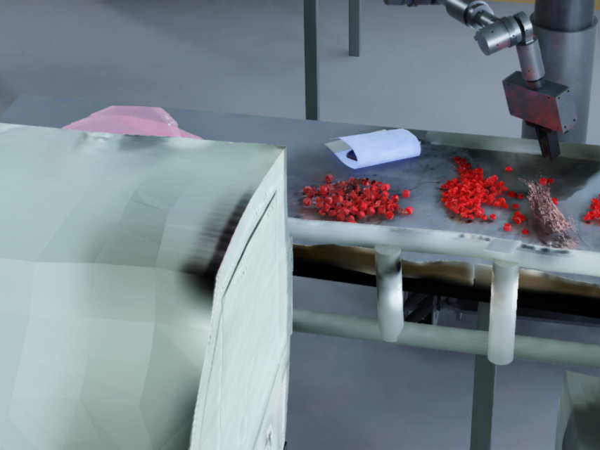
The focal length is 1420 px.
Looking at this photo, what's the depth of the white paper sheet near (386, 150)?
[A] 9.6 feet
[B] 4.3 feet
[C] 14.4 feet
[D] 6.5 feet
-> [A] 9.6 feet
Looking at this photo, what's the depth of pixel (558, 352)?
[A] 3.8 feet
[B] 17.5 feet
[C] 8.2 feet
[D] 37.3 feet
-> [C] 8.2 feet
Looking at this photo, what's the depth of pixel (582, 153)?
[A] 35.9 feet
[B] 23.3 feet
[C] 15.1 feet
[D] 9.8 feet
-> [D] 9.8 feet
